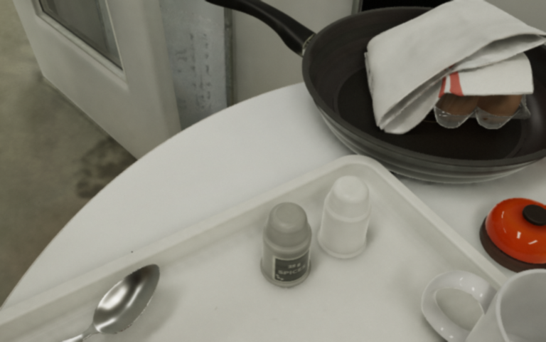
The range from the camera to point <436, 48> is 52.6 centimetres.
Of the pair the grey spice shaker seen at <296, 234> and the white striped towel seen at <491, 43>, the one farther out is the white striped towel.
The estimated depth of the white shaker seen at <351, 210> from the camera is 37.3 centimetres.
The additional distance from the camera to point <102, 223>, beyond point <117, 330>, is 11.1 centimetres.
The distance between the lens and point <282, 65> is 117.3 centimetres.
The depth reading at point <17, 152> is 157.3 centimetres.
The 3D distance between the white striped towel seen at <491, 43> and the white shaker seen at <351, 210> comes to 26.7 centimetres.
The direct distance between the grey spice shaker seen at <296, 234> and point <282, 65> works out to 88.1 centimetres.
